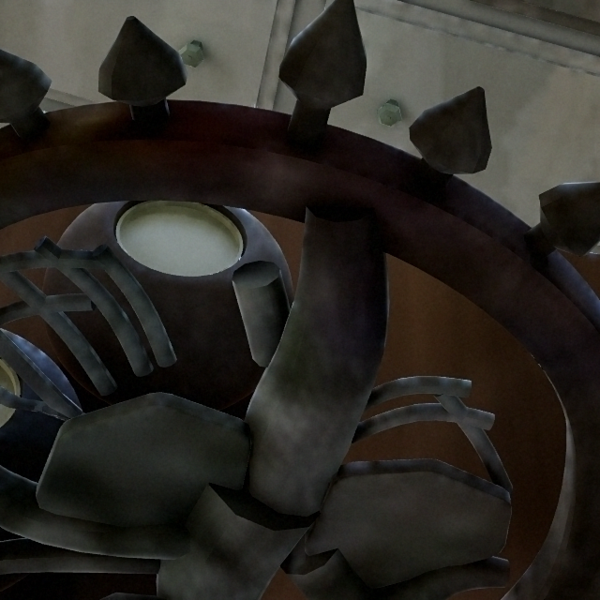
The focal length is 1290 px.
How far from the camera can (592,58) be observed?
1531 millimetres

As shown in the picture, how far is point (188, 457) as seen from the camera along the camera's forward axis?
175mm

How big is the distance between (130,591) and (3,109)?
0.745ft

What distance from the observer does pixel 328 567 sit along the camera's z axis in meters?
0.185

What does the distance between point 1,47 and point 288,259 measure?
130.4 cm

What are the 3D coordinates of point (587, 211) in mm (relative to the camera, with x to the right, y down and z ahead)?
(34, -10, 153)

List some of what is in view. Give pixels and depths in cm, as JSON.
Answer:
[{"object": "dark metal ornament", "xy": [110, 506], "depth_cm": 18.4}]

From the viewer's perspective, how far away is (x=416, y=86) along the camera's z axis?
5.234 ft

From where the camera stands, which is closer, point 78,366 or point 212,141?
point 212,141

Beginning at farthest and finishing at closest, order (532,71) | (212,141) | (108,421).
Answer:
(532,71) > (108,421) > (212,141)

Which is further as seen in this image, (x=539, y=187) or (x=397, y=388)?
(x=539, y=187)

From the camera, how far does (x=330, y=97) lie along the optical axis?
0.145 meters

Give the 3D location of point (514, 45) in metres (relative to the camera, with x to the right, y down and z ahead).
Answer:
(0.255, -0.303, 1.540)

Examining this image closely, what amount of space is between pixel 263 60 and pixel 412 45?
190 millimetres

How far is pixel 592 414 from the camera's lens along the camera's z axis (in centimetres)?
17.0

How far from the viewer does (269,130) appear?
153mm

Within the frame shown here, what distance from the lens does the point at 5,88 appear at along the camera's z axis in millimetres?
150

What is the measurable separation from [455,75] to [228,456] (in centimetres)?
144.5
